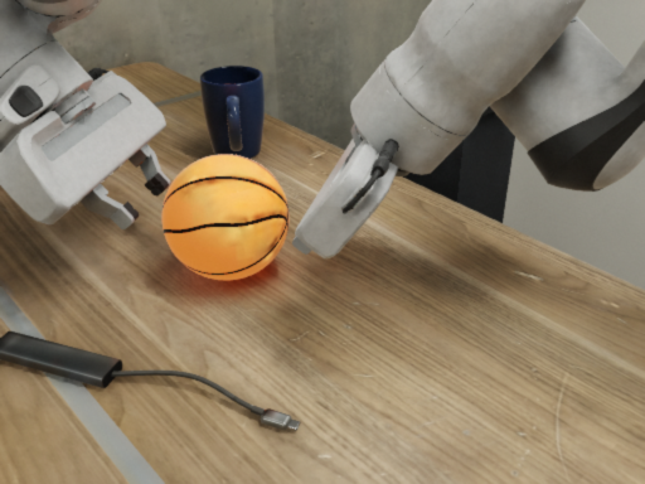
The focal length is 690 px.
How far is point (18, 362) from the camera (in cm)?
56.3
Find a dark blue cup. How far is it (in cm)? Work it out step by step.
Pixel: (229, 87)
Endpoints: (204, 112), (264, 112)
Size in the image = 264 - 204 = 60 px
Real size ≈ 7.6 cm
Depth = focal length · real size / size in the image = 690 · 7.6 / 60 = 87.4 cm
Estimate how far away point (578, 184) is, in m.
0.536
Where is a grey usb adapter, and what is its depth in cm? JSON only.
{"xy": [87, 367], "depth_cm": 54.9}
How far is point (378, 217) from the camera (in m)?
0.778
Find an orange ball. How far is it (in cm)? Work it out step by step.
Pixel: (227, 217)
Endpoints: (180, 172), (270, 262)
Size in the image = √((270 - 180)² + (262 - 172)²) = 127 px
Real size ≈ 11.5 cm
Depth = focal length · real size / size in the image = 690 · 11.5 / 127 = 62.5 cm
